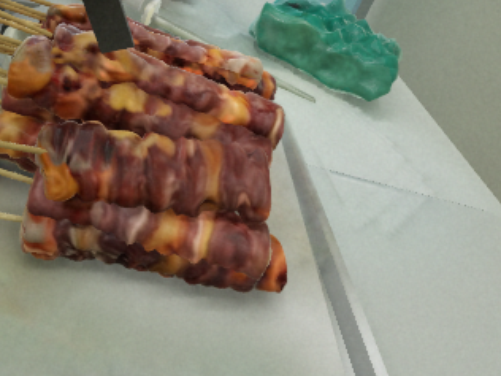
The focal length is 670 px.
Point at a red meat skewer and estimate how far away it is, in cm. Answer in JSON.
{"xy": [205, 100], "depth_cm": 51.3}
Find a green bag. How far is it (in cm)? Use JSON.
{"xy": [316, 42], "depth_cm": 96.1}
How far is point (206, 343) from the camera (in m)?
0.46
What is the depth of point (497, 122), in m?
1.33
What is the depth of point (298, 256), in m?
0.57
